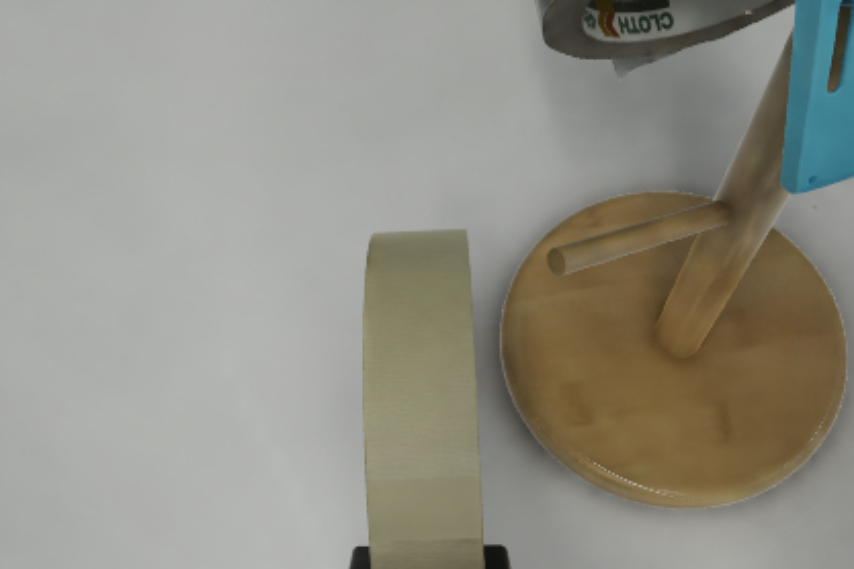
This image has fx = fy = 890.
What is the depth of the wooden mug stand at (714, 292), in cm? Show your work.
True size ≈ 15.0 cm
Edges: (631, 192), (829, 430)
Size in pixels = √((829 - 631)² + (430 - 192)²) = 310 px
Depth = focal length × true size / size in pixels = 890 × 15.0 / 310 = 43.1 cm
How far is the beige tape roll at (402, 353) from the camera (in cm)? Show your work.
True size ≈ 2.4 cm
Edges: (364, 451), (478, 446)
Size in pixels = √((478 - 364)² + (451 - 446)²) = 114 px
Depth = focal length × true size / size in pixels = 890 × 2.4 / 114 = 18.7 cm
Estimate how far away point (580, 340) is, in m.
0.42
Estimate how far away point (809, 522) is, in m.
0.40
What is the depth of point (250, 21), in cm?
51.3
